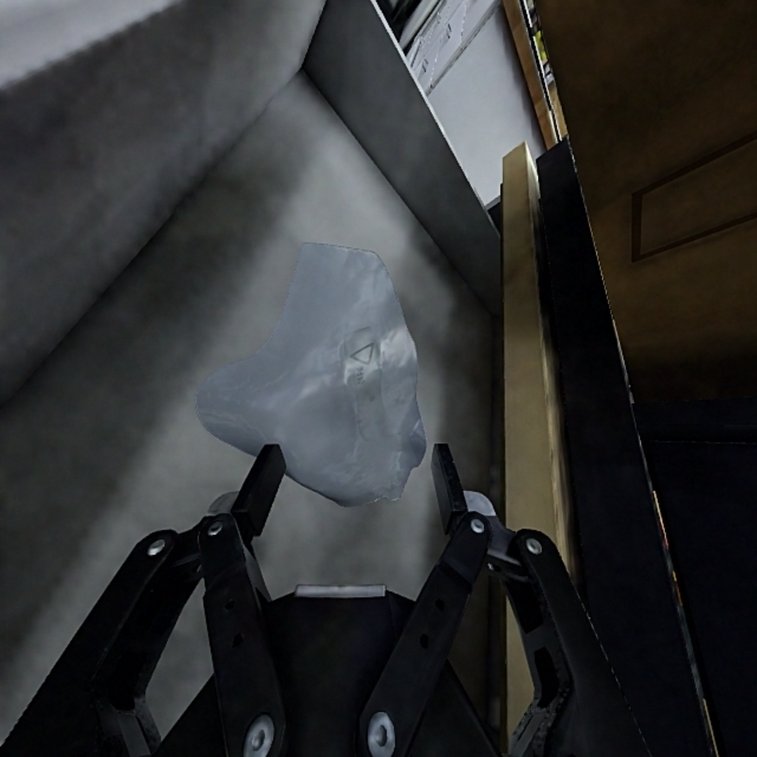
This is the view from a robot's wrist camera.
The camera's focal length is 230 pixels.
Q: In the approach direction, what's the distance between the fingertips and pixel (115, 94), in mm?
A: 16 millimeters
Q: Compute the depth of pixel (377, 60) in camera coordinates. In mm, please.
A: 252 millimeters
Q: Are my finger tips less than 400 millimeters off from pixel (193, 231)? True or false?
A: true
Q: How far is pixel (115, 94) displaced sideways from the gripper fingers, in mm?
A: left by 76 millimeters
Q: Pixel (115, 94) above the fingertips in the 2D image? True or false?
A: true
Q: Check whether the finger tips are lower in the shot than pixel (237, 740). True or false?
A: false
